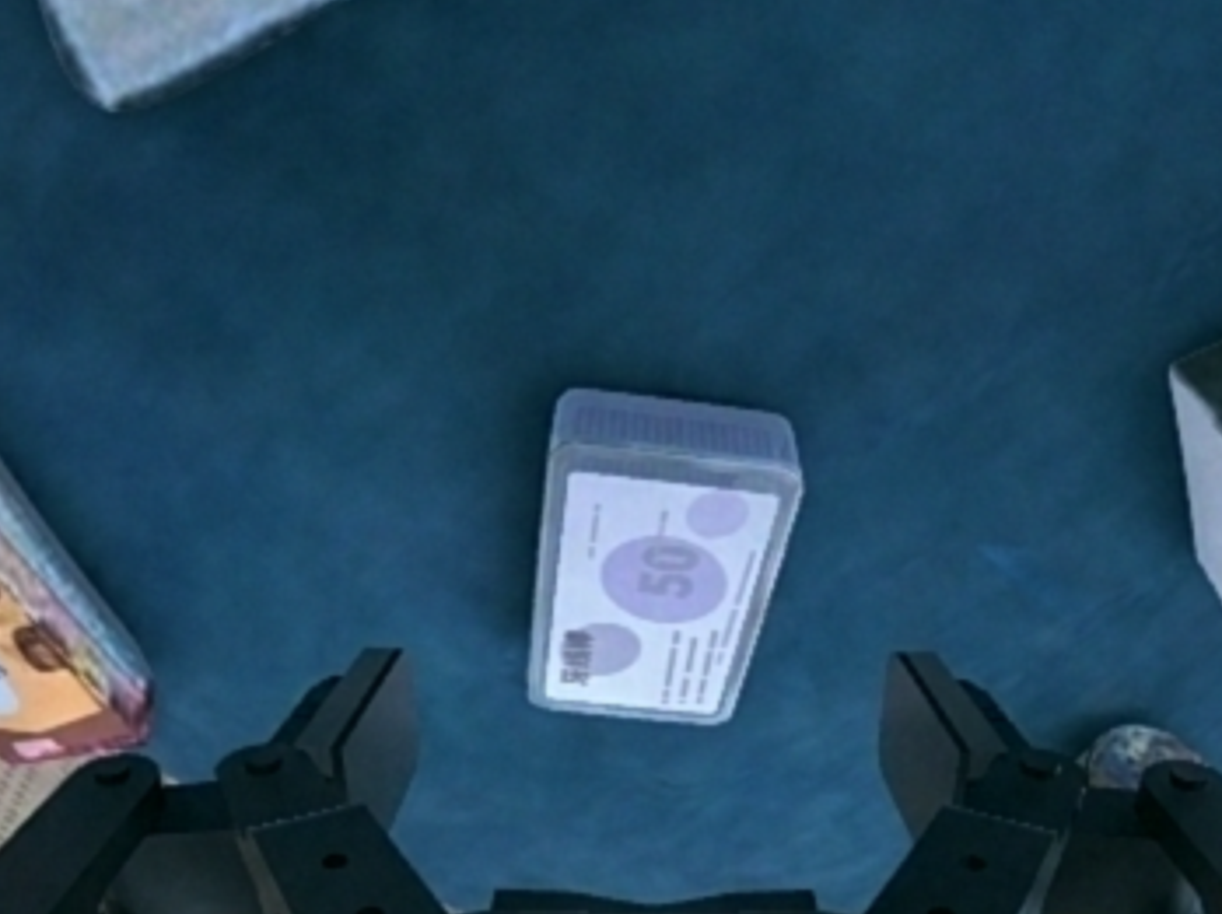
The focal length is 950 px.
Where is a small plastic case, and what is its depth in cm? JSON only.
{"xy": [695, 527], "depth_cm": 21.7}
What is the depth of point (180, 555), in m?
0.25
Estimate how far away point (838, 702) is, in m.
0.29
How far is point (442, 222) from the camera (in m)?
0.20
